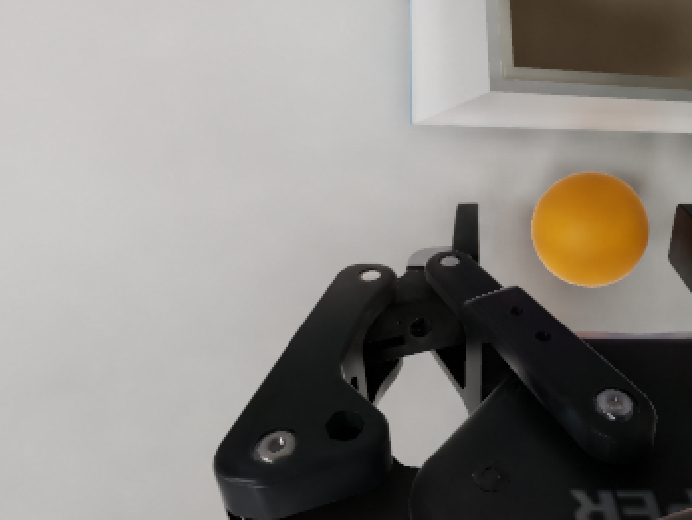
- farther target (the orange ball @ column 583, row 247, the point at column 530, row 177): The point at column 530, row 177
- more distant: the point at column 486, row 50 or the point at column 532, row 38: The point at column 532, row 38
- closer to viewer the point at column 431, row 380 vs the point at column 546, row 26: The point at column 546, row 26
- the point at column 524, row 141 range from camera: 0.170 metres
